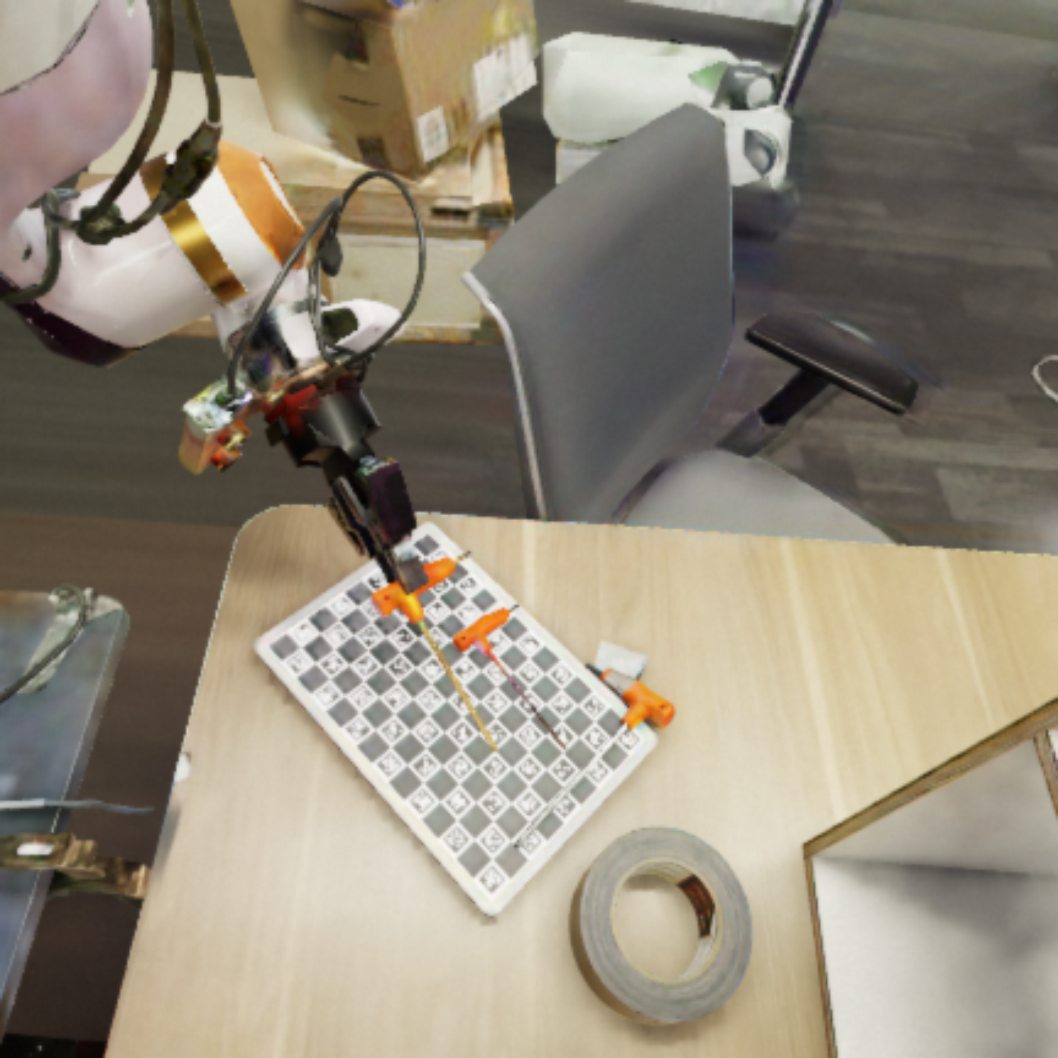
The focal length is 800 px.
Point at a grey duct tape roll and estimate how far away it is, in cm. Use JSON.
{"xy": [591, 895], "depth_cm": 57.7}
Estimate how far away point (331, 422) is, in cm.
59.3
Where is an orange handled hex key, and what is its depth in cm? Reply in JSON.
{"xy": [660, 711], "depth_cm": 67.4}
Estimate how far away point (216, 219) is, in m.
0.487
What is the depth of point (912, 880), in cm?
64.6
